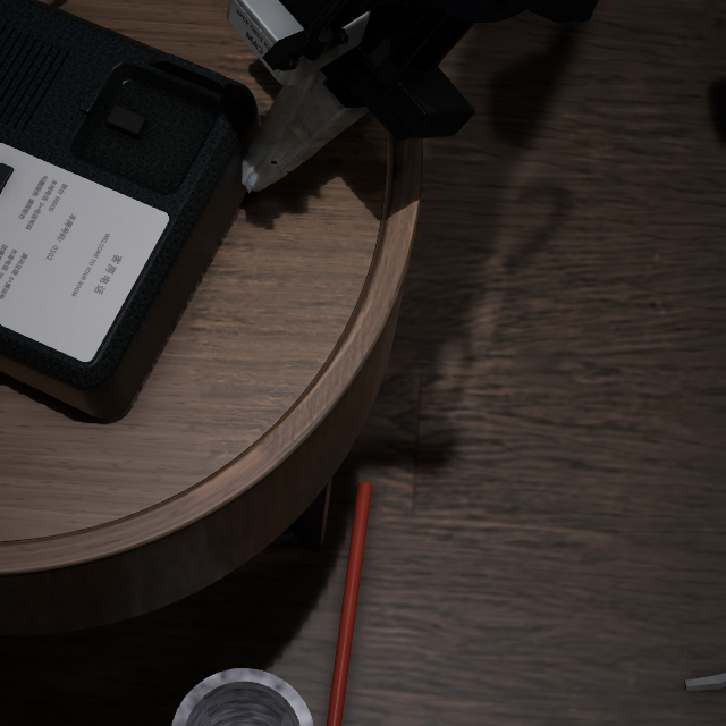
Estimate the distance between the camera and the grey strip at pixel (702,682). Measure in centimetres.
I'd estimate 144 cm.

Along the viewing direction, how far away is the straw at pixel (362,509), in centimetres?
The depth is 147 cm.

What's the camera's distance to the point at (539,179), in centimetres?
It's about 156 cm away.

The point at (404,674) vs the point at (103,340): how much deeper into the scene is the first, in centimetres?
58 cm behind.

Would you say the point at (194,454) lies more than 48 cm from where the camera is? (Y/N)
Y

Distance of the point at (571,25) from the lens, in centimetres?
I'd estimate 160 cm.

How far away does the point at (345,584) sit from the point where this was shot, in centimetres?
Roughly 145 cm.

